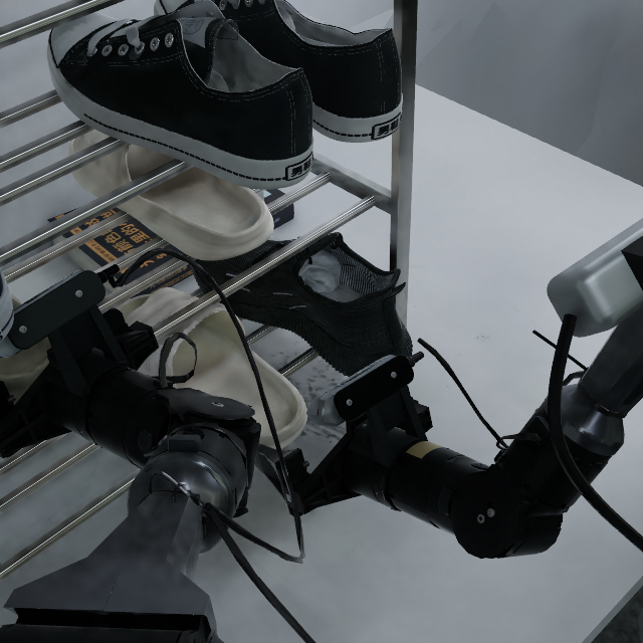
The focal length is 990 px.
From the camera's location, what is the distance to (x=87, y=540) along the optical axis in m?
0.926

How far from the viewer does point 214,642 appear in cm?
37.2

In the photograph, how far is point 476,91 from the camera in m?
1.789

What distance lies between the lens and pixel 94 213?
2.316 ft

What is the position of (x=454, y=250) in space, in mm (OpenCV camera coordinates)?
(167, -89, 1245)

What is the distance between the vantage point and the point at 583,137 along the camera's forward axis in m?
2.167

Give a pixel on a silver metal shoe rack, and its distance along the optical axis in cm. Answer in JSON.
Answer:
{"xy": [403, 168], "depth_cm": 91.1}

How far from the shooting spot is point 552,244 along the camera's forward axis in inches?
49.24

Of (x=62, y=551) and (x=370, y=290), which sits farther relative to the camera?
(x=370, y=290)

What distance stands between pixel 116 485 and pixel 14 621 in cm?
14.4

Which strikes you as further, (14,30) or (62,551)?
(62,551)

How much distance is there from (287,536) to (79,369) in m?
0.331

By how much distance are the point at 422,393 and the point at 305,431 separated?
134 mm

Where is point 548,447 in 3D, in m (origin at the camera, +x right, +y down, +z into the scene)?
(0.146, 0.081, 0.639)

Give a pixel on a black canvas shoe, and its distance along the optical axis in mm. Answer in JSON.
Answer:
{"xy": [165, 88], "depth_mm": 720}

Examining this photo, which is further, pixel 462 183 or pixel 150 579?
pixel 462 183

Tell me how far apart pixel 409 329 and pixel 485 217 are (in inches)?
9.58

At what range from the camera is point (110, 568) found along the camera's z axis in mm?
413

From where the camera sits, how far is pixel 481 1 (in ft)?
5.477
